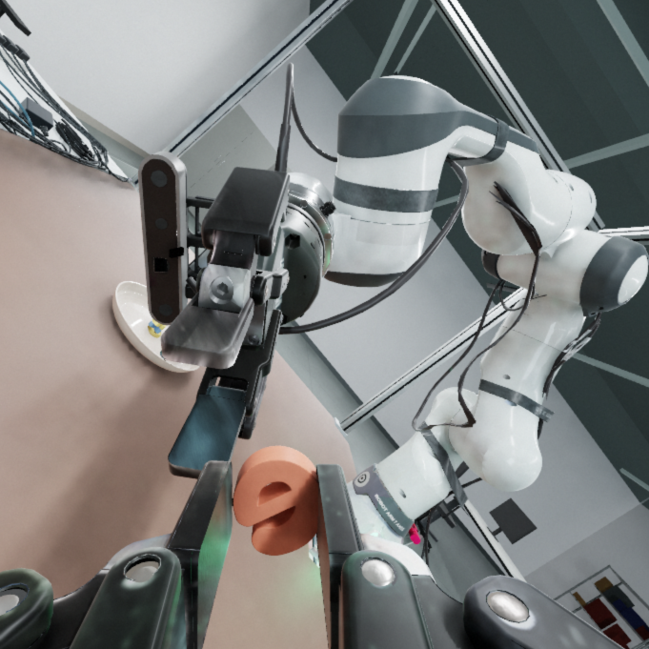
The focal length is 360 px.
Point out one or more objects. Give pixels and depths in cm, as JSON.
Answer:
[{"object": "orange letter", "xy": [285, 512], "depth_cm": 10.7}]

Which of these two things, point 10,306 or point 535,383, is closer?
point 10,306

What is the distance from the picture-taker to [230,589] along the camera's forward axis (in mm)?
411

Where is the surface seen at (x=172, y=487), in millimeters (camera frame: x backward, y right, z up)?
(-428, -189, -193)

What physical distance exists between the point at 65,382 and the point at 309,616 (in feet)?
1.451

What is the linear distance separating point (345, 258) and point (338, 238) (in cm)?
2.1

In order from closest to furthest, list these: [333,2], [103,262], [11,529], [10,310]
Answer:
[11,529] → [10,310] → [103,262] → [333,2]

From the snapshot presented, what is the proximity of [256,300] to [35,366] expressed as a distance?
0.365 m

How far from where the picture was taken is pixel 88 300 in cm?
51.3

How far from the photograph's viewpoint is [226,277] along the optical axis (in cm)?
12.4

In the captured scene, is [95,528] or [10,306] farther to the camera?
[10,306]

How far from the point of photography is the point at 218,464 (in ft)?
0.320

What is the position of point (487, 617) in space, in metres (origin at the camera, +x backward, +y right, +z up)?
(-0.056, 0.022, -0.041)

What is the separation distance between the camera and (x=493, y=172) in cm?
41.2

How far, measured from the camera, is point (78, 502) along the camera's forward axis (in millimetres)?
312

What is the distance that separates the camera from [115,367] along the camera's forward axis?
47.4 centimetres

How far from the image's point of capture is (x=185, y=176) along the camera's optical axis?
0.775ft

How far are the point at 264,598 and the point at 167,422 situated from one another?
0.822 feet
